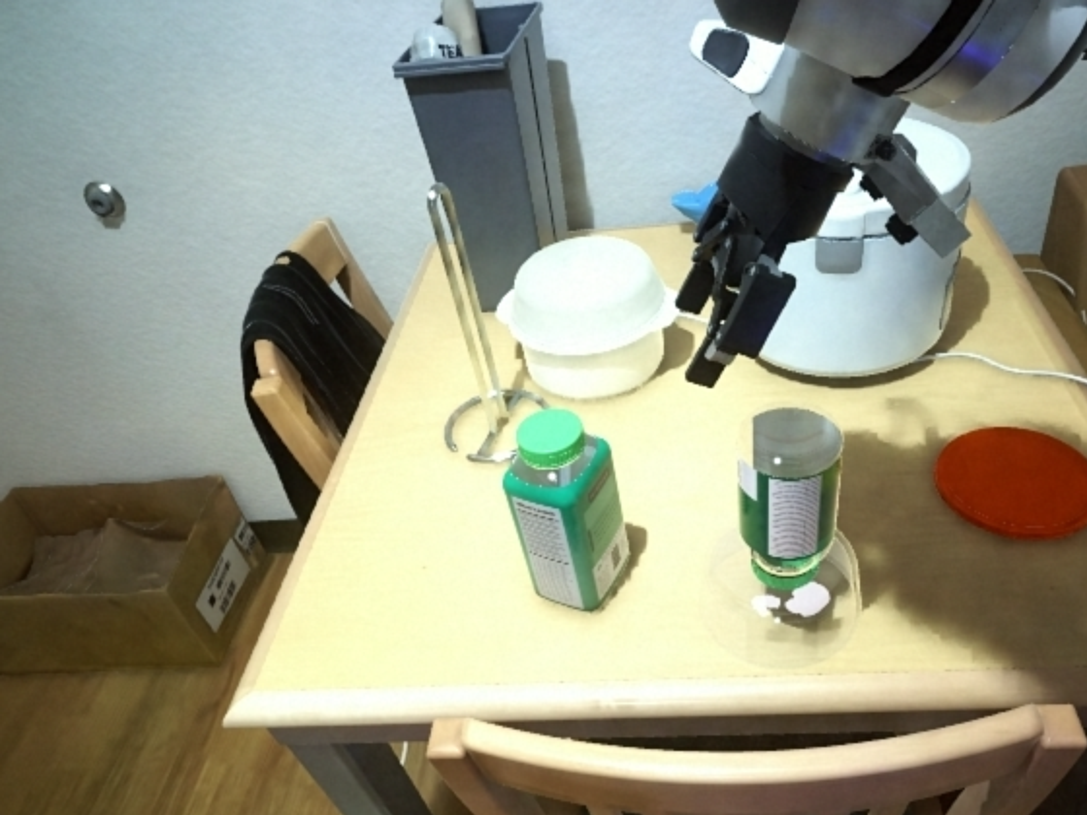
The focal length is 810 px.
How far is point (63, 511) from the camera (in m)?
1.901
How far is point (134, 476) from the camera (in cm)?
184.7
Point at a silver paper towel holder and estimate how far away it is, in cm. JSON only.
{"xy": [505, 412], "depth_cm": 100.8}
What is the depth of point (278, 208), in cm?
138.5
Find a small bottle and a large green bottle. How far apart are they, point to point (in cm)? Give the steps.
Small bottle: at (773, 441), depth ≈ 60.8 cm
Large green bottle: at (559, 546), depth ≈ 72.3 cm
Gap in the image plane ≈ 19.1 cm
Depth gap = 72.3 - 60.8 = 11.5 cm
Distance = √(gap in the image plane² + depth gap²) = √(19.1² + 11.5²) = 22.3 cm
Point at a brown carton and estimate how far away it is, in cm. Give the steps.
Position in the image: (94, 544)
Edges: (129, 483), (135, 669)
Size in pixels = √((135 - 129)² + (669 - 483)²) = 186 px
Actual size ≈ 41.6 cm
Distance = focal length · actual size / size in pixels = 810 · 41.6 / 186 = 181.2 cm
